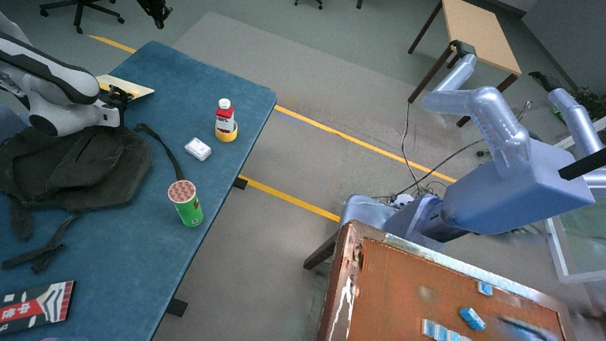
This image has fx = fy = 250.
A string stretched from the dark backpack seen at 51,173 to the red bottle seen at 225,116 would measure 0.599 meters.
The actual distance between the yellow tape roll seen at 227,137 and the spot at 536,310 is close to 1.419 meters.
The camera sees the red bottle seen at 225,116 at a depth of 0.940 meters.
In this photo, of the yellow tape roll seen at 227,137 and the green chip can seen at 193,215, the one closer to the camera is the green chip can.
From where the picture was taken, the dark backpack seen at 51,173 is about 0.826 meters away.
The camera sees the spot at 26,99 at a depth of 0.989 meters.
